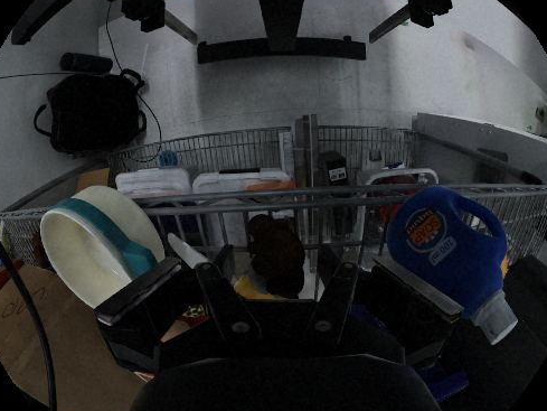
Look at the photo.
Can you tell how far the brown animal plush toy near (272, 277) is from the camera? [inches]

Approximately 5.1 inches

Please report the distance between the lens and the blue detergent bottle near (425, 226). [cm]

Approximately 11.7 centimetres

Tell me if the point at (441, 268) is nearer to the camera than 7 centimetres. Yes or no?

No

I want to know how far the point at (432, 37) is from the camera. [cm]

Approximately 58.4 centimetres

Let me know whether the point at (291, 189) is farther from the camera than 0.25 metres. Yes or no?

No

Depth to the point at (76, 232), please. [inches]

Approximately 6.6 inches

